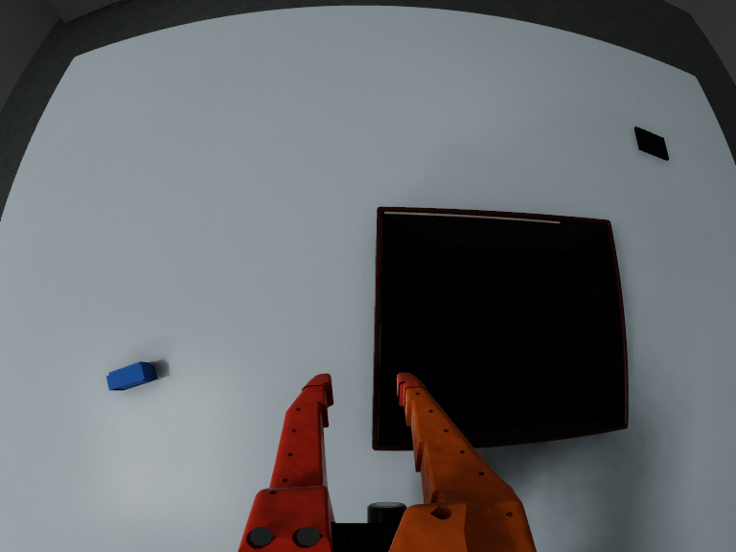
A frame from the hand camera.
How far into the scene is the spot at pixel (290, 230), counting from the camera?
23.0 cm
depth of the blue rectangular block at (130, 380)
19.0 cm
Say the depth of the spot at pixel (242, 522).
18.2 cm
Give the depth of the spot at pixel (713, 120) relative to the camera.
26.3 cm
